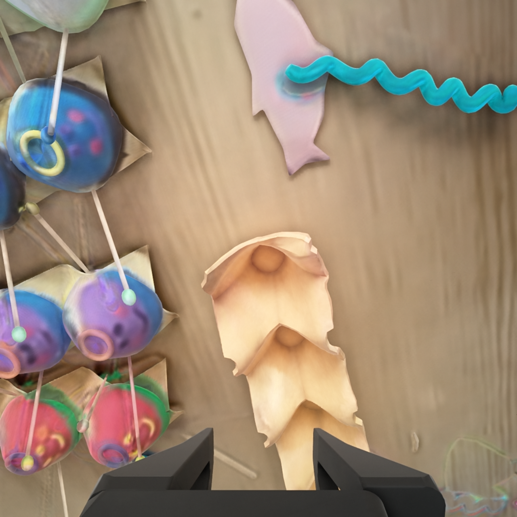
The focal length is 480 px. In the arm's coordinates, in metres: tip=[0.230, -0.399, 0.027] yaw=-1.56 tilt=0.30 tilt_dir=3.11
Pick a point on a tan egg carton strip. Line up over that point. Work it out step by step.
Tan egg carton strip: pixel (255, 320)
Where the gripper would land: (263, 349)
Offset right in the picture ~ -0.004 m
Offset up in the picture ~ 0.027 m
Picture right, in the arm's axes = (cos(yaw), sin(yaw)) = (cos(-1.56), sin(-1.56)) = (0.011, -1.000)
Picture up, in the arm's axes = (-sin(yaw), cos(yaw)) = (1.000, 0.011)
Move = offset right * picture right + offset up * picture up = -0.004 * (0.011, -1.000) + 0.027 * (1.000, 0.011) = (0.027, 0.004) m
Target = tip + move = (0.230, -0.399) + (0.027, 0.004) = (0.257, -0.395) m
Length of the move = sqrt(0.027**2 + 0.004**2) = 0.027 m
Already lined up (within 0.02 m)? 0.027 >= 0.02, so no
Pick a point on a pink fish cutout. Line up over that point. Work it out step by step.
Pink fish cutout: pixel (297, 83)
Where the gripper would land: (263, 349)
Offset right in the picture ~ 0.013 m
Offset up in the picture ~ 0.128 m
Picture right, in the arm's axes = (cos(yaw), sin(yaw)) = (cos(-1.56), sin(-1.56)) = (0.011, -1.000)
Picture up, in the arm's axes = (-sin(yaw), cos(yaw)) = (1.000, 0.011)
Move = offset right * picture right + offset up * picture up = 0.013 * (0.011, -1.000) + 0.128 * (1.000, 0.011) = (0.128, -0.012) m
Target = tip + move = (0.230, -0.399) + (0.128, -0.012) = (0.358, -0.411) m
Length of the move = sqrt(0.128**2 + (-0.012)**2) = 0.129 m
Already lined up (within 0.02 m)? 0.129 >= 0.02, so no
